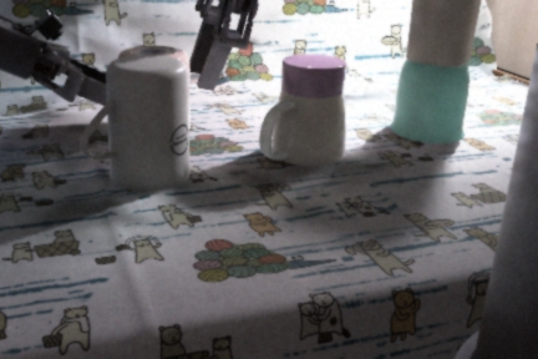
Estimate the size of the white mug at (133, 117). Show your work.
True span ≈ 12.7 cm
Edges: (132, 56), (135, 190)
Span in pixels = √((135 − 132)² + (190 − 56)²) = 134 px
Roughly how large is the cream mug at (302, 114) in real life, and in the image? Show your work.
True span ≈ 11.7 cm
Edges: (302, 54), (302, 165)
Span in pixels = 165 − 54 = 111 px
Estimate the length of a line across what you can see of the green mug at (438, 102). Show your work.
True span ≈ 7.9 cm
Edges: (396, 98), (467, 105)
Span in pixels = √((467 − 396)² + (105 − 98)²) = 71 px
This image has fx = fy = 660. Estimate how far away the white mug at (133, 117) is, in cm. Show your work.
Depth = focal length × true span ÷ span in pixels = 660 × 12.7 ÷ 134 = 62.6 cm
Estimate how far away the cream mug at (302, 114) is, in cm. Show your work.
Depth = focal length × true span ÷ span in pixels = 660 × 11.7 ÷ 111 = 69.6 cm
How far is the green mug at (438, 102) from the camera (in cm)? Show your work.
Depth = focal length × true span ÷ span in pixels = 660 × 7.9 ÷ 71 = 73.4 cm
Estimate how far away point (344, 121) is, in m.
0.692
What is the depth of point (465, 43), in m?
0.716
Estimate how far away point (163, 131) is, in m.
0.608
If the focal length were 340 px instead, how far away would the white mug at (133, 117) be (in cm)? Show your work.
Depth = focal length × true span ÷ span in pixels = 340 × 12.7 ÷ 134 = 32.2 cm
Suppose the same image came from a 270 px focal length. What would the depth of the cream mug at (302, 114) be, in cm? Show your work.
Depth = focal length × true span ÷ span in pixels = 270 × 11.7 ÷ 111 = 28.5 cm
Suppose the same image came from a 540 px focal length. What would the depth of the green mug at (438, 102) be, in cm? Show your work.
Depth = focal length × true span ÷ span in pixels = 540 × 7.9 ÷ 71 = 60.1 cm
